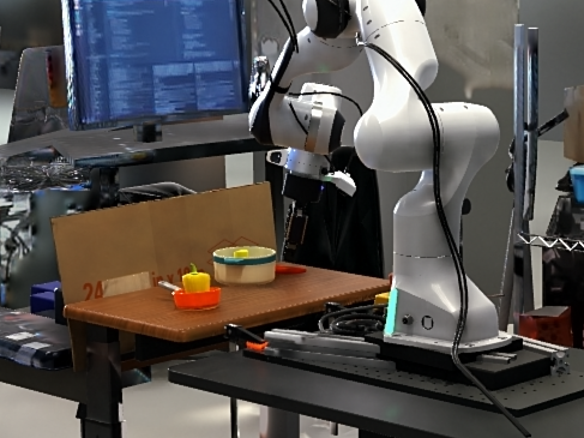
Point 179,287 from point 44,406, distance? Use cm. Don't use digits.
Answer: One hundred sixty-three centimetres.
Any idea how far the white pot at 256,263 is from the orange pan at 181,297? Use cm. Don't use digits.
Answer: Twenty-five centimetres.
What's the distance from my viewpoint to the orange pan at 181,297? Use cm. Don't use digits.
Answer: Three hundred sixty-seven centimetres.
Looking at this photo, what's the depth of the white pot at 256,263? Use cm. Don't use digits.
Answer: Three hundred eighty-eight centimetres.
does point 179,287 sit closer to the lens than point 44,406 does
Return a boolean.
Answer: True
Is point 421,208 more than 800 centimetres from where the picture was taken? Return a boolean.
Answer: False
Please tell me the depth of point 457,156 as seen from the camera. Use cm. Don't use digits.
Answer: Three hundred thirty centimetres.
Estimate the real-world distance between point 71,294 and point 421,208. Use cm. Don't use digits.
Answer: Eighty centimetres.
